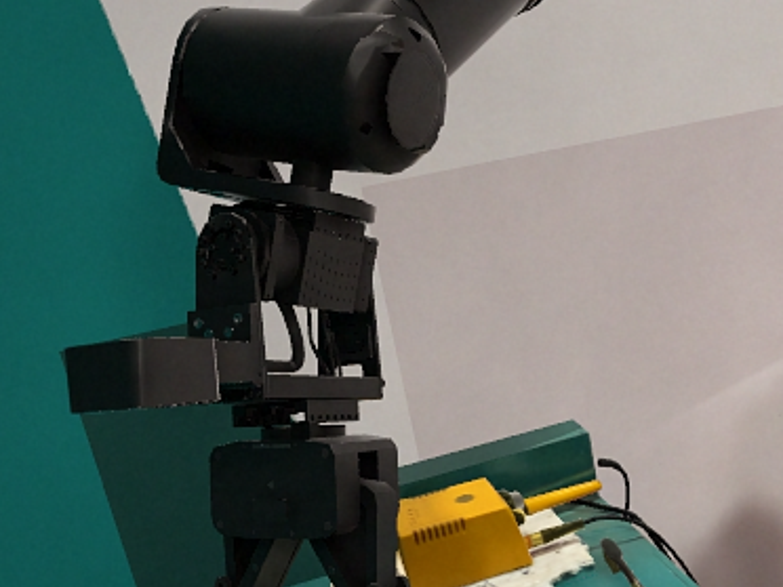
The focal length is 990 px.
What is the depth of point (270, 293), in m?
0.469
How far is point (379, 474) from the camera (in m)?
0.500
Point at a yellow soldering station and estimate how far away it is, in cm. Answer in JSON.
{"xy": [466, 535], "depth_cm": 64.1}
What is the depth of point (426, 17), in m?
0.514
